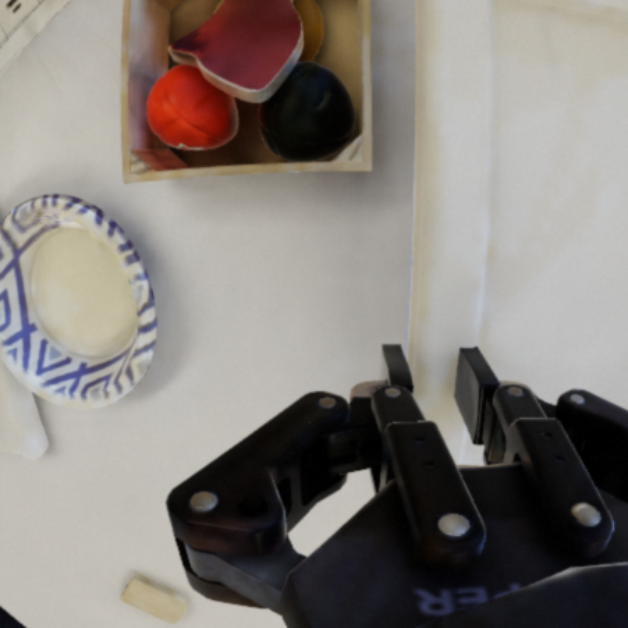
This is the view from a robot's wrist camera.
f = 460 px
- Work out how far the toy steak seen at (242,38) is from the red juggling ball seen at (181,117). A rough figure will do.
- roughly 0.05 metres
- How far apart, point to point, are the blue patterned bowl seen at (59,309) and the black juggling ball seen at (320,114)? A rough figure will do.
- roughly 0.24 metres
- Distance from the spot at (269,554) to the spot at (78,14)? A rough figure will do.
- roughly 0.35 metres
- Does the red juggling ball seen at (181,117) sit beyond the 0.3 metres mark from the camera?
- no
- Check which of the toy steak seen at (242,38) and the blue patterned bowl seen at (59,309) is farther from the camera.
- the blue patterned bowl
